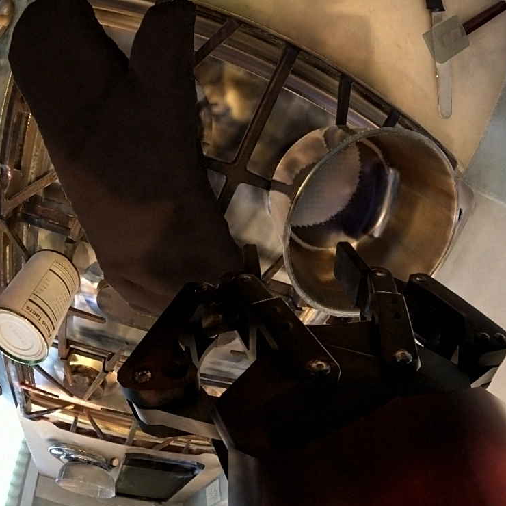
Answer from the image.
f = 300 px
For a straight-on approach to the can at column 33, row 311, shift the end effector 22.0 centimeters left and 6.8 centimeters down.
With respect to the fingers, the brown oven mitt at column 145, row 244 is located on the left.
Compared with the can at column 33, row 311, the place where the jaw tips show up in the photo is higher.
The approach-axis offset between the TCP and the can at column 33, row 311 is 3.1 centimeters.
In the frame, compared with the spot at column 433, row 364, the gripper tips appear higher.
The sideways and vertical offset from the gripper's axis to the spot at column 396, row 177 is 14.7 centimeters right and 2.7 centimeters up.
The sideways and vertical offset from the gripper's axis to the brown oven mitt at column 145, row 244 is 11.8 centimeters left and 3.2 centimeters down.
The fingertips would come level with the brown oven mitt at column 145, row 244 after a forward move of 9.4 centimeters.
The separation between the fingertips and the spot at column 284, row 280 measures 27.9 centimeters.
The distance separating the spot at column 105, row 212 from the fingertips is 17.8 centimeters.
